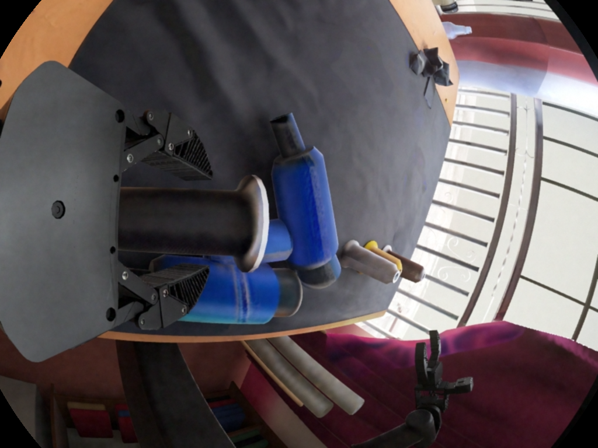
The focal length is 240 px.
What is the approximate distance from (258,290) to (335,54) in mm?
356

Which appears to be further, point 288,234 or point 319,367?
point 319,367

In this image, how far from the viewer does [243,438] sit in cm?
112.0

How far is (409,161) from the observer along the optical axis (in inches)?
21.46

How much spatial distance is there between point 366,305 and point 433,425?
0.422 m

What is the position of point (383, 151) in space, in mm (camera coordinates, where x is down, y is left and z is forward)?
(-150, -175, 452)

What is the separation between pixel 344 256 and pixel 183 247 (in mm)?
346

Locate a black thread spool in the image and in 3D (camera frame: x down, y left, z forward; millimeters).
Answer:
[170, 229], at (4, 84, 139)

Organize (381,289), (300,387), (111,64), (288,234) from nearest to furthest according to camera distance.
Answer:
(111,64), (288,234), (381,289), (300,387)

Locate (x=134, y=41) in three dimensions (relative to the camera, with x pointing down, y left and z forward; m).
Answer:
(-0.177, 0.159, 0.138)

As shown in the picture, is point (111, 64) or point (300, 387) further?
point (300, 387)

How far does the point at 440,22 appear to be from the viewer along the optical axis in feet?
1.703

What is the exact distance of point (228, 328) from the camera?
0.324 metres

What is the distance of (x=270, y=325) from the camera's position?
0.386 metres

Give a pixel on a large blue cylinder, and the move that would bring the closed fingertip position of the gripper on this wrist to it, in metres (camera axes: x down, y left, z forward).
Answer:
(310, 230), offset (0.009, -0.097, 0.099)

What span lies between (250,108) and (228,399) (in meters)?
2.026

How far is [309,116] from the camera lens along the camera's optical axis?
1.005ft

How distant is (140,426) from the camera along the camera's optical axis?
286mm

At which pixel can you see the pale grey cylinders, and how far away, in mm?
(317, 373), 899 mm

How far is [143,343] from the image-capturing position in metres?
0.452

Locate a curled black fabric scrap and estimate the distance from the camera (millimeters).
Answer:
(424, 65), 472 millimeters
